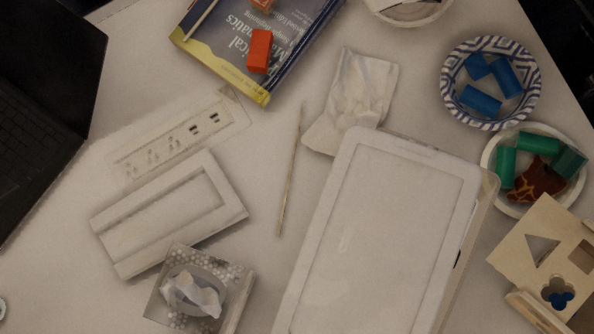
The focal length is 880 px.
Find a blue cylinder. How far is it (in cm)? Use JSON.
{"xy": [509, 86], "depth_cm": 132.3}
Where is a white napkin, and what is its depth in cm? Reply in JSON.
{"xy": [362, 97], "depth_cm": 135.7}
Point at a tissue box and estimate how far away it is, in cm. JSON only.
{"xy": [205, 295], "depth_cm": 118.5}
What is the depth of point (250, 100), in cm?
137.1
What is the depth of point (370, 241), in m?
1.206
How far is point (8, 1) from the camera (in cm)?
129.9
